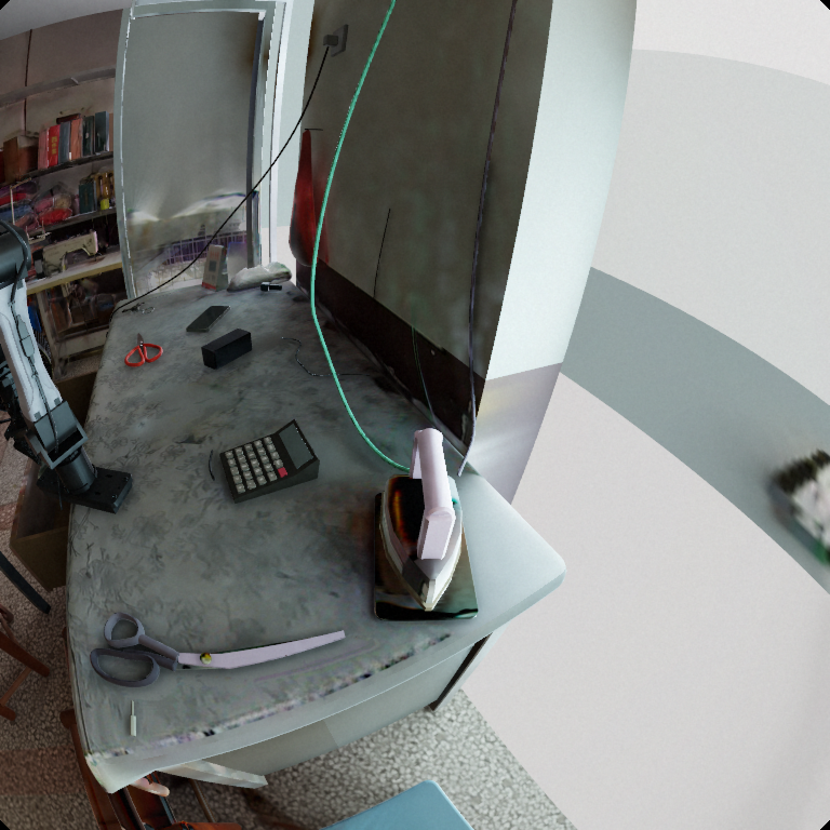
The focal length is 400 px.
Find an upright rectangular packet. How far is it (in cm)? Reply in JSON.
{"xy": [219, 278], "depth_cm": 124.5}
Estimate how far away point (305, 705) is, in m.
0.34
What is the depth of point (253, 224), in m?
1.35
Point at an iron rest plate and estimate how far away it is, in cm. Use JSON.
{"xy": [457, 594], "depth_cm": 46.4}
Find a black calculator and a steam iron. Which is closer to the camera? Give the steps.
Black calculator: at (252, 468), depth ≈ 59.1 cm
Steam iron: at (425, 516), depth ≈ 40.4 cm
Depths: 40.4 < 59.1
Answer: steam iron
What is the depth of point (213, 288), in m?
1.26
